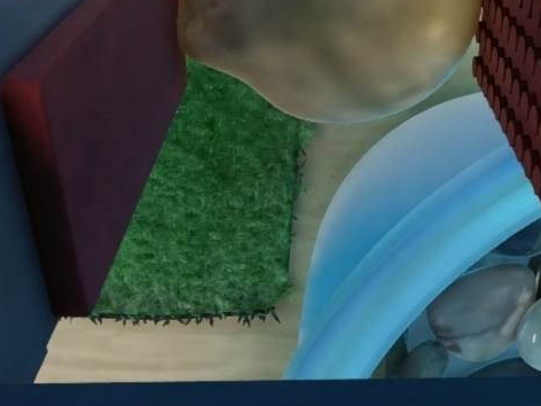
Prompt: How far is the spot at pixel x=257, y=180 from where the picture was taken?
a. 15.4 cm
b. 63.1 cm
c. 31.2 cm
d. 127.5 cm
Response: c

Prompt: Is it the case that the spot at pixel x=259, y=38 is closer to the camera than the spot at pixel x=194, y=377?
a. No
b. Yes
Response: b

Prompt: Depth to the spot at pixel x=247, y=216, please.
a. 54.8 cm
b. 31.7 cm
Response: b

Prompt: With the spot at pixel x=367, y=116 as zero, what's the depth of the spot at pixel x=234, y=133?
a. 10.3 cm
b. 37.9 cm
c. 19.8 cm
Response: c

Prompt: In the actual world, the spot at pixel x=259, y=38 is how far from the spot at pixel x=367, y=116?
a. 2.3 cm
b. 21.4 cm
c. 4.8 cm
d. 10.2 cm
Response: a

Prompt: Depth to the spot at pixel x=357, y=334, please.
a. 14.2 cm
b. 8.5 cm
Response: a

